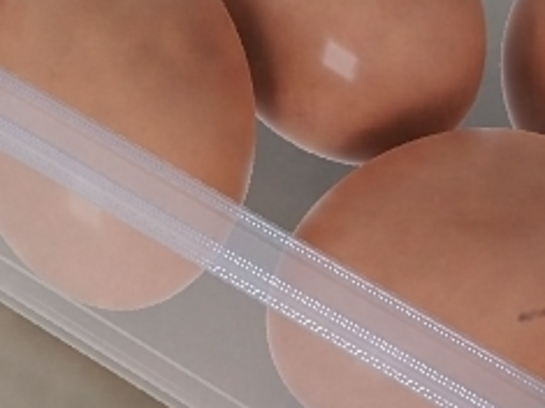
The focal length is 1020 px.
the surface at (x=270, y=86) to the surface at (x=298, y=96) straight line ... 0.5 centimeters
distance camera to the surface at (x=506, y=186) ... 13.4 centimeters
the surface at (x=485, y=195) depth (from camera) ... 13.2 centimeters
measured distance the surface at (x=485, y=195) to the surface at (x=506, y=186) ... 0.3 centimeters
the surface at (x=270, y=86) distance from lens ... 15.7 centimeters
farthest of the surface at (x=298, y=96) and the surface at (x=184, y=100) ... The surface at (x=298, y=96)
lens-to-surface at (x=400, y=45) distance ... 15.0 centimeters
